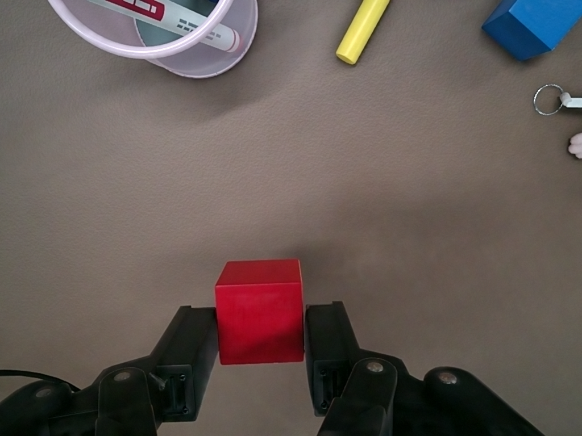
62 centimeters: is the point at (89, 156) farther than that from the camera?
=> No.
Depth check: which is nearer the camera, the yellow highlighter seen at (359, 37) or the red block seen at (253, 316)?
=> The red block.
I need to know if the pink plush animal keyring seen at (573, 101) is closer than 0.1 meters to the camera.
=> No.
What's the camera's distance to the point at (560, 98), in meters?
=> Approx. 0.263 meters.
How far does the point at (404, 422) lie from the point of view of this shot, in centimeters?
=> Approx. 10.4 centimeters.
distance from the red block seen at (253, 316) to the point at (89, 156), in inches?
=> Approx. 7.4 inches.
